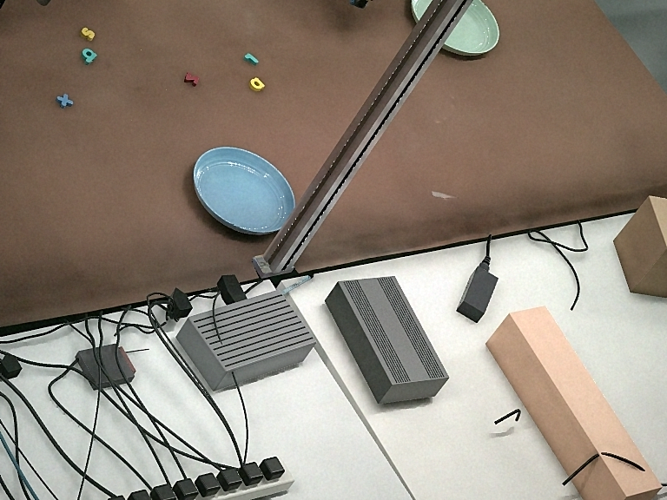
* **camera depth of the blue plate near (248, 194):** 4.6 meters
* **sensor-to-surface at (597, 398) distance:** 4.6 meters
* **Euclidean the blue plate near (248, 194)–the dark grey power supply near (388, 364):** 0.4 meters
* **the dark grey power supply near (388, 364) depth (from camera):** 4.4 meters
